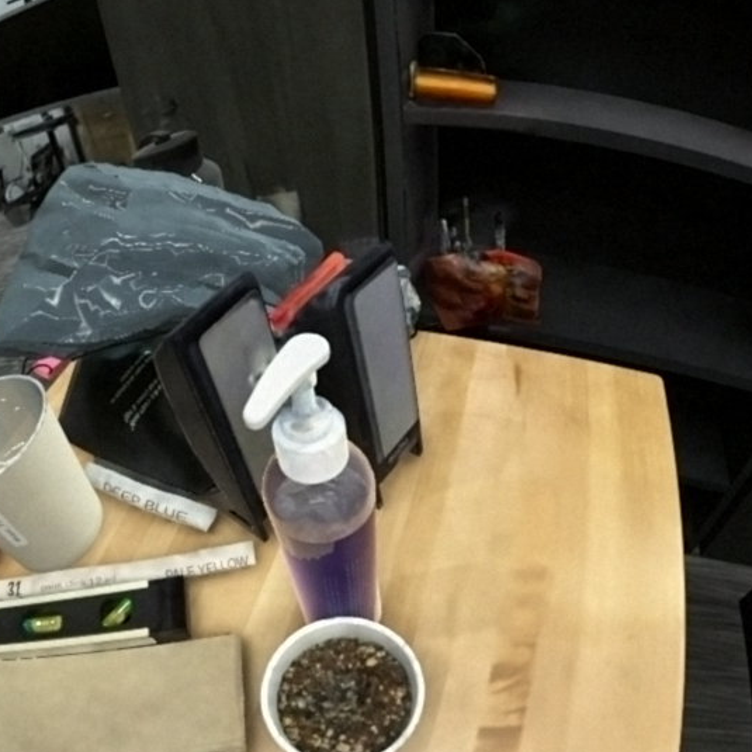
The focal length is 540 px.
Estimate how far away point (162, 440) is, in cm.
40.9
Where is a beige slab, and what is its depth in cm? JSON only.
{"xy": [152, 704], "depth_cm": 28.8}
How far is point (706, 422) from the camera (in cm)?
121.3
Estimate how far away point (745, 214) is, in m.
0.883
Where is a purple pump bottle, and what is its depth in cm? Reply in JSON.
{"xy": [332, 548], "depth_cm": 22.1}
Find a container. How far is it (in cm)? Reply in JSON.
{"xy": [40, 491], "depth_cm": 31.2}
